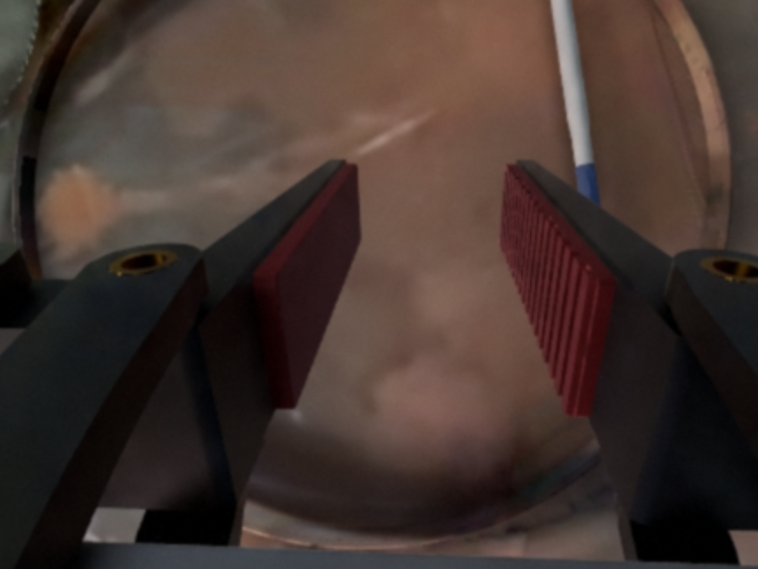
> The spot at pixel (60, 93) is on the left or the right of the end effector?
Left
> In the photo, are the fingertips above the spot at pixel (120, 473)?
Yes
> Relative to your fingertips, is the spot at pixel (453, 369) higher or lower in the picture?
Lower
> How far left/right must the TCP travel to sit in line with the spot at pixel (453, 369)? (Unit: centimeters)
Right 1.1 centimeters
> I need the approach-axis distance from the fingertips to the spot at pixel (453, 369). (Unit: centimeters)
Around 3.5 centimeters
